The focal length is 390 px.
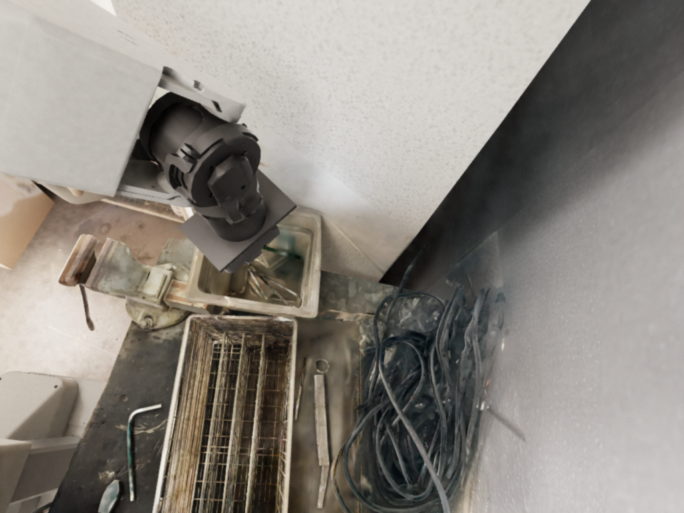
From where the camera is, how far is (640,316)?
419 mm

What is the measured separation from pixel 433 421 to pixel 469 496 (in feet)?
0.41

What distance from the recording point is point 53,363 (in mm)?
1666

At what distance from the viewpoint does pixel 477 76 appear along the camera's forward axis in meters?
0.34

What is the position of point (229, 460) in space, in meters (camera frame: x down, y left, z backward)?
(0.276, 0.152, -0.530)

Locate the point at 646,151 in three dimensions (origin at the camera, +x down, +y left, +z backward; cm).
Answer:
(-12.7, -37.0, -47.7)

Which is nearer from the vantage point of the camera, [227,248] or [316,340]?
[227,248]

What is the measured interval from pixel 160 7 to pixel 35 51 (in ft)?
0.75

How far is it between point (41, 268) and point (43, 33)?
205.0 cm

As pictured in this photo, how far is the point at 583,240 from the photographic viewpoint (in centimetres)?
54.9

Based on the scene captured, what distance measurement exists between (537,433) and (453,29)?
508mm

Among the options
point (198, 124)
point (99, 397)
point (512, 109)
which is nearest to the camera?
point (198, 124)

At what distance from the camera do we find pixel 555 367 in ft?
1.75

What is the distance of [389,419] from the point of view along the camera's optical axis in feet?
2.22

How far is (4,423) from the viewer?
118.8cm

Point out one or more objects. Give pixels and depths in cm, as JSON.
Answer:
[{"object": "wire basket", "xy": [195, 429], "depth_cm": 58.7}, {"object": "bench vice", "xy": [142, 294], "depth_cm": 63.7}, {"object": "large hex key", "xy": [129, 431], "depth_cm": 61.1}, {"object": "long grey bar", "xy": [318, 417], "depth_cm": 65.3}, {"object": "cable coil", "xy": [381, 397], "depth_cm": 66.3}]

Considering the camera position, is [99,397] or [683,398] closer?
[683,398]

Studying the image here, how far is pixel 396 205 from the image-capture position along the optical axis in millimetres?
545
